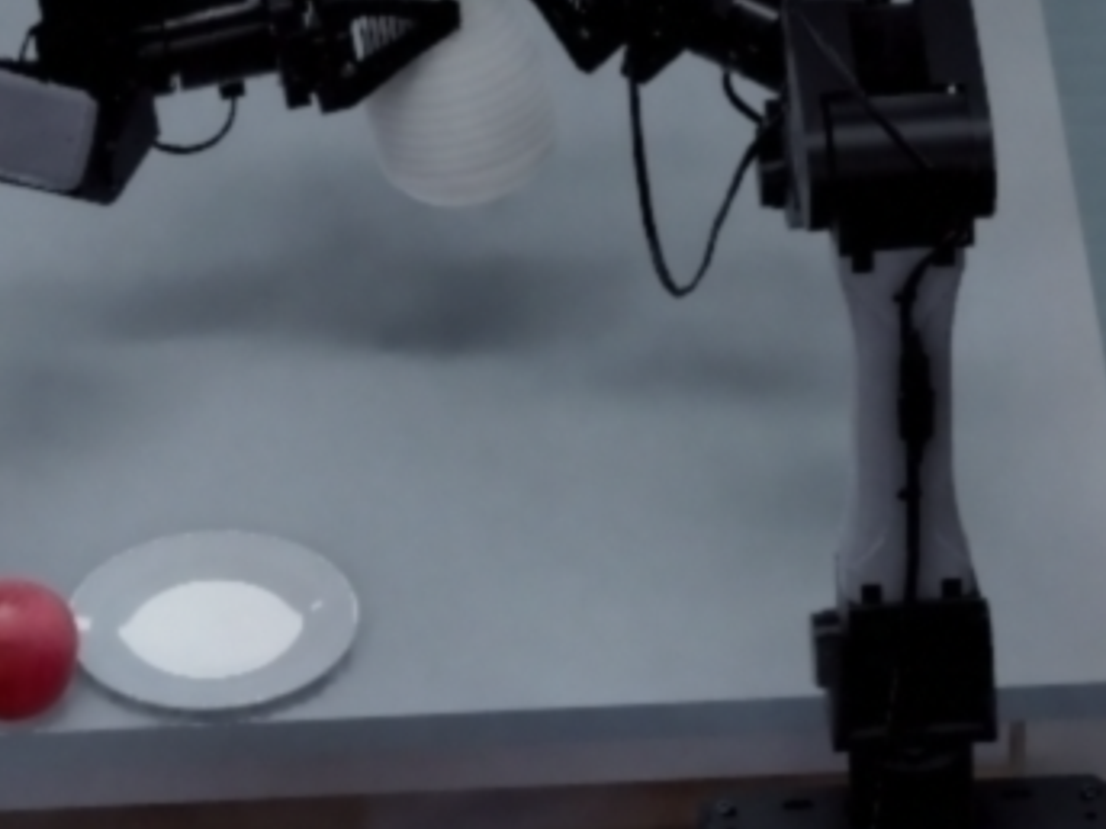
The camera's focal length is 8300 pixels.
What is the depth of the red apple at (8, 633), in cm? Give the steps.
Real size: about 7.7 cm
Endpoints: (8, 578), (8, 722)
Apparent size = 722 - 578 = 144 px
Distance = focal length * real size / apparent size = 8300 * 7.7 / 144 = 443.8 cm
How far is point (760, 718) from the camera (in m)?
4.343
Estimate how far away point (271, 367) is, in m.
4.613
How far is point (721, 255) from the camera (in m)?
4.656
